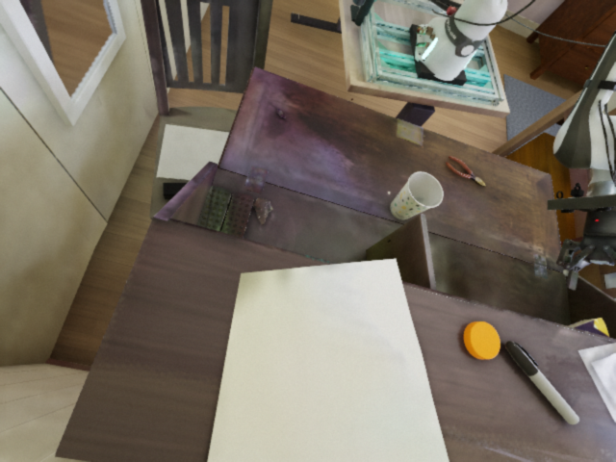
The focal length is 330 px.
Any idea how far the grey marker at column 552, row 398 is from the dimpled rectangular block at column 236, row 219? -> About 60.9 cm, straight-line.
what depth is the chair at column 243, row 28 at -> That's 97.2 cm.
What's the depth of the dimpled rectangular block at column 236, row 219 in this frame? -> 70.1 cm from the camera.
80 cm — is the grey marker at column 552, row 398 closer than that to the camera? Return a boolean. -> True
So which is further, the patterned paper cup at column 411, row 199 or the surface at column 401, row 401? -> The patterned paper cup at column 411, row 199, I'd say.
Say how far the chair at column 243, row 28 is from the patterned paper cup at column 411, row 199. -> Just about 70.8 cm.
